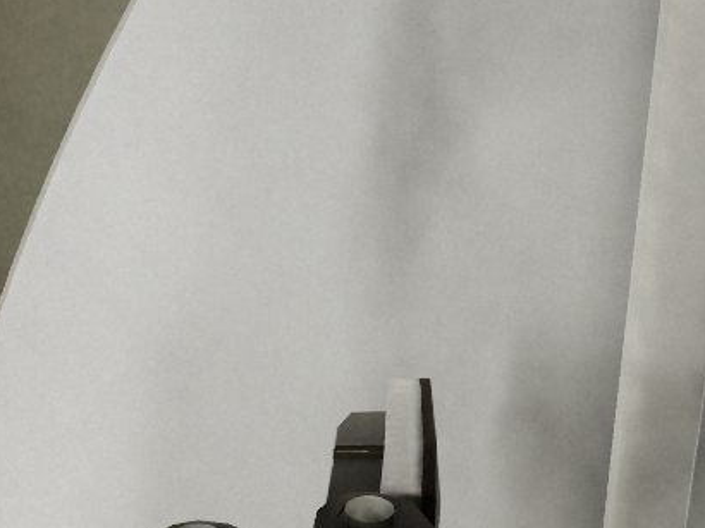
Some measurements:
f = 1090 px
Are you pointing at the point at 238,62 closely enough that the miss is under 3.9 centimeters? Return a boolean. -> False
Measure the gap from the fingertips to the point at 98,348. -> About 10.2 centimeters straight-line.
